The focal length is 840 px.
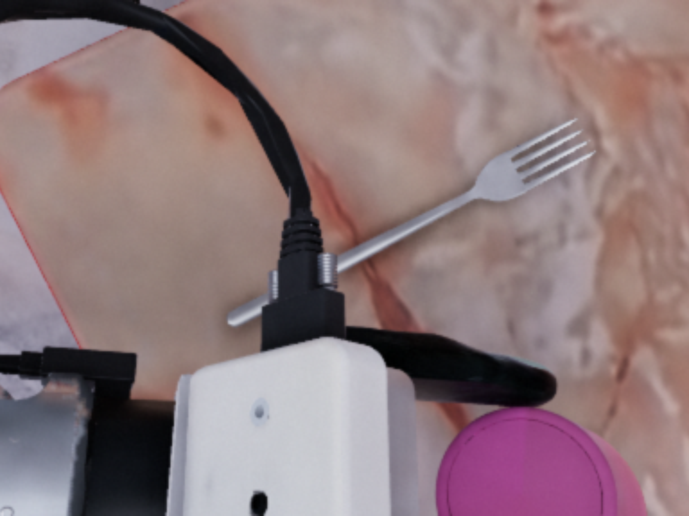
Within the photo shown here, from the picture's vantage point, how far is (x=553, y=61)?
1.480 ft

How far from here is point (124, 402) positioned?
225 millimetres

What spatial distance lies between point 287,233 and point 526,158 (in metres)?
0.263

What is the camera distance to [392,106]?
43.5 cm

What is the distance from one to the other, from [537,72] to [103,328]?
25.9cm

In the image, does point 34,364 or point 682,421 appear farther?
point 682,421

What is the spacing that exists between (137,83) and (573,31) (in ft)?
0.759

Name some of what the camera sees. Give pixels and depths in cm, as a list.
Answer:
- silver fork (499, 185): 43.2 cm

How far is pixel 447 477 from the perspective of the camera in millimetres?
268

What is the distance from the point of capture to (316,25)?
0.436 meters

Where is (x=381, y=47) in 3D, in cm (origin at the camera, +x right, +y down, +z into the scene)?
(1.9, -11.0, 43.9)

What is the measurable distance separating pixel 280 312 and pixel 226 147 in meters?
0.240

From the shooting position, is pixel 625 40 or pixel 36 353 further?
pixel 625 40

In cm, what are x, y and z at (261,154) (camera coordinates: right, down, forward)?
(-4.2, -5.2, 42.2)

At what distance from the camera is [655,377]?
0.434 m

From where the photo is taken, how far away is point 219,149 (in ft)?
1.376

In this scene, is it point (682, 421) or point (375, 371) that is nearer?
point (375, 371)

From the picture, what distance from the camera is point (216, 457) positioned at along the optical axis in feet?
0.606
